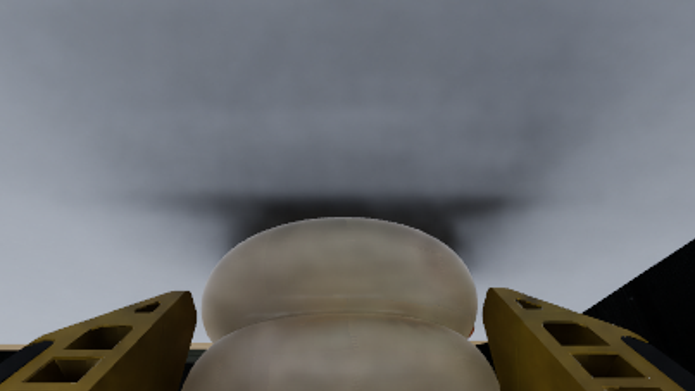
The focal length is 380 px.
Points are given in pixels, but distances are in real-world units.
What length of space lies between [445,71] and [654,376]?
0.250 feet

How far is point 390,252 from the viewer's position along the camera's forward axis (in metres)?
0.114

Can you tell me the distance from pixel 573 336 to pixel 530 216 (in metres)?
0.043

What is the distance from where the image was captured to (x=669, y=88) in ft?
0.287

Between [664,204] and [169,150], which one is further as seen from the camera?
[664,204]

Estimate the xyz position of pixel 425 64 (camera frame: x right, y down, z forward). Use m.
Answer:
(0.017, -0.029, 0.081)

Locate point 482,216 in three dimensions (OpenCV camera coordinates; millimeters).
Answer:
(47, 6, 135)

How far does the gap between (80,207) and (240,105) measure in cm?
7.7

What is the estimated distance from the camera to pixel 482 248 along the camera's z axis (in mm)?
156

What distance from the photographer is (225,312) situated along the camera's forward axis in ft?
0.400

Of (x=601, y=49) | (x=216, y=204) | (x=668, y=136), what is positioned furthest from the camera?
(x=216, y=204)

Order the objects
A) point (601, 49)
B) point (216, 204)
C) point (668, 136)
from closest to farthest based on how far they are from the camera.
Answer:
point (601, 49), point (668, 136), point (216, 204)

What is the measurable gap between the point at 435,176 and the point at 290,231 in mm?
47

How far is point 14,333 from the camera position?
0.248 m

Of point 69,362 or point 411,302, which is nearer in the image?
point 69,362

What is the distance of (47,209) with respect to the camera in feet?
0.423

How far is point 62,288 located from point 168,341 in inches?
4.53

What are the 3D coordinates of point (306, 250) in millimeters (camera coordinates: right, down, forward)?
(-12, 15, 113)

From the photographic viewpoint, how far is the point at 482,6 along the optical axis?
0.230 ft

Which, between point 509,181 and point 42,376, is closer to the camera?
point 42,376

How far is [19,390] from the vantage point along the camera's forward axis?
0.079m

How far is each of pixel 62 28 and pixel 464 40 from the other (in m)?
0.080

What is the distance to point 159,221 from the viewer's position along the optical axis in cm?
13.6
